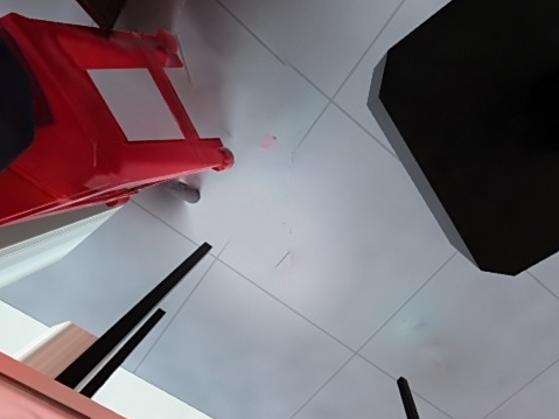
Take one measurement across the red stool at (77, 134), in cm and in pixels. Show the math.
Actual size ≈ 37.9 cm
Edge pixels: (56, 22), (91, 206)
Size in pixels = sqrt((91 - 56)^2 + (206 - 22)^2) = 187 px
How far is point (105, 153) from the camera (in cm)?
53.8
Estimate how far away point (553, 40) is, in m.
0.64
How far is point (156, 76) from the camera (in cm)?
73.7
